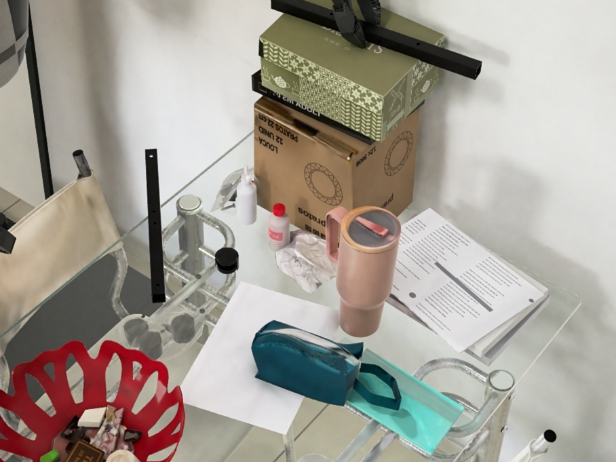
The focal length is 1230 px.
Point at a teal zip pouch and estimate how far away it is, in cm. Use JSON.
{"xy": [297, 372], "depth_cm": 210.4}
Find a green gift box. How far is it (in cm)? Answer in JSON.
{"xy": [313, 53], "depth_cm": 214.3}
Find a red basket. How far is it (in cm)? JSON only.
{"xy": [66, 401], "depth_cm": 205.4}
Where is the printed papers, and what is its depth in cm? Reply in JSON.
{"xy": [494, 294], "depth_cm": 224.3}
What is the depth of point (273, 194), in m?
2.407
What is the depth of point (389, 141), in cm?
227.1
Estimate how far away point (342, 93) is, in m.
2.124
